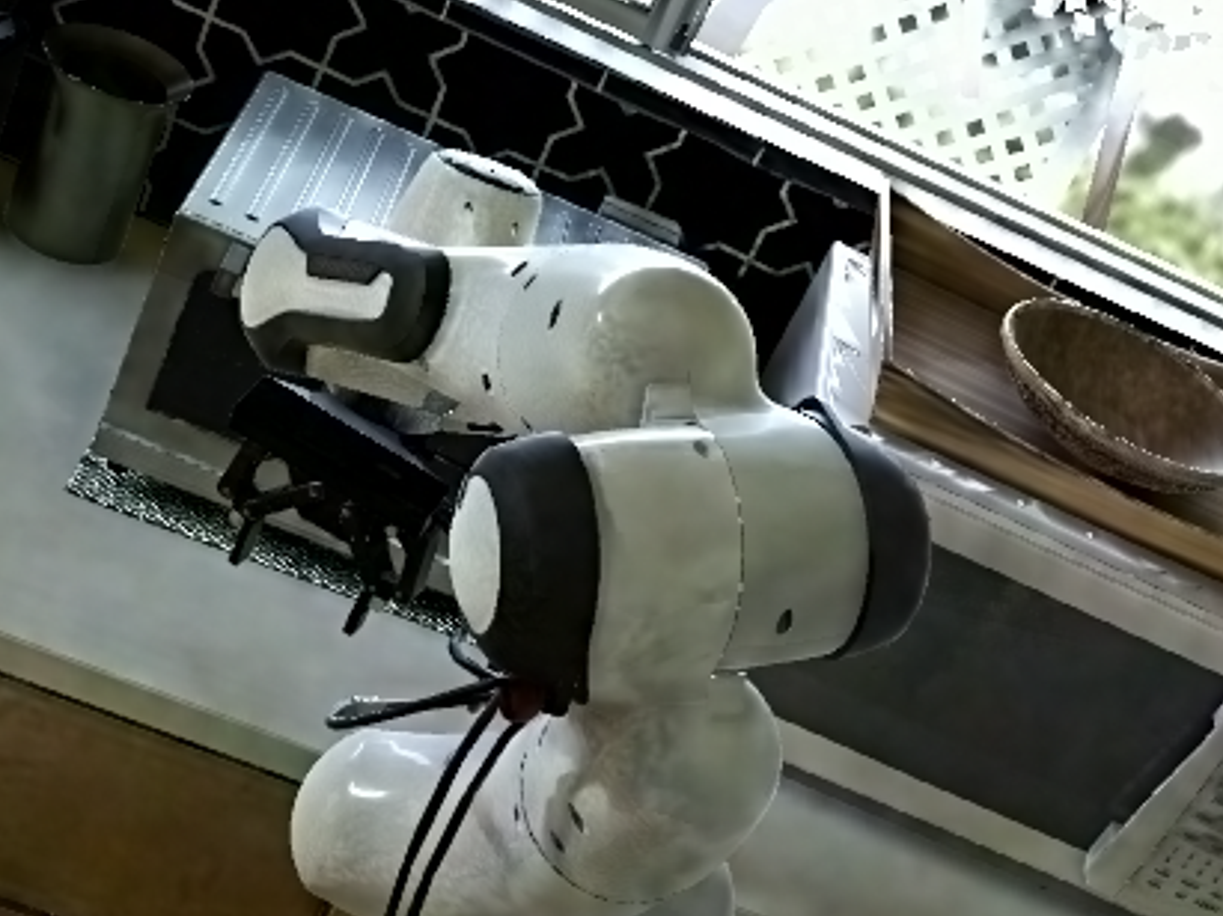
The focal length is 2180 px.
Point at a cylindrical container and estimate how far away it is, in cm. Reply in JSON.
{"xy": [90, 81], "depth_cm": 195.4}
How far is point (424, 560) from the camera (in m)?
1.456
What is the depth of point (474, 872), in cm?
110.7
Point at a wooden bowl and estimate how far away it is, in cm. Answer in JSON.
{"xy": [1135, 394], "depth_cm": 194.1}
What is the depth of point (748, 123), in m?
2.042
